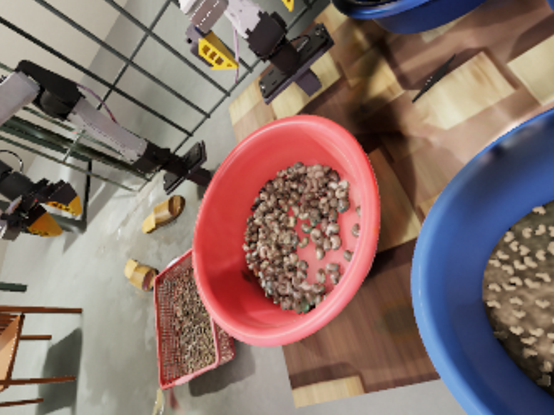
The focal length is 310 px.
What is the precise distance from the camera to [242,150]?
0.730m

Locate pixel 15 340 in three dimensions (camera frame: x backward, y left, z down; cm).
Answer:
(-120.8, 112.7, 57.5)

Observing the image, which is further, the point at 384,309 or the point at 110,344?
the point at 110,344

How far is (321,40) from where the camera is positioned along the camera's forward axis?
72.9cm

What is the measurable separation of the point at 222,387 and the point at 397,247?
55.2 centimetres

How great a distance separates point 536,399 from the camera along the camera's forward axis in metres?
0.380

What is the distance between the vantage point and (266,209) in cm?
78.9

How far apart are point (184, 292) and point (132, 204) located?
0.680 m

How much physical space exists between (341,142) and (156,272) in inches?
33.03

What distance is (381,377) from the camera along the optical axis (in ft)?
1.774

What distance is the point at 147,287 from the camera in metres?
1.085

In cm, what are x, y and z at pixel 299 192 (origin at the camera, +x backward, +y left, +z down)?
(-77.5, -5.2, -3.5)

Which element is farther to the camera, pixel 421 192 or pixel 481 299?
pixel 421 192

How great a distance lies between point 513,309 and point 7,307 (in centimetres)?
171.3

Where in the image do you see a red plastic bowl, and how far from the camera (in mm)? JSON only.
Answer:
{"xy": [317, 139], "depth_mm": 633}

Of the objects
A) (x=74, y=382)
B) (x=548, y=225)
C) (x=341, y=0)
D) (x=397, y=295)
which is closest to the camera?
(x=548, y=225)

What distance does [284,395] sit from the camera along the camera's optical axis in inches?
25.29

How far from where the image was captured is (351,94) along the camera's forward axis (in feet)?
2.540
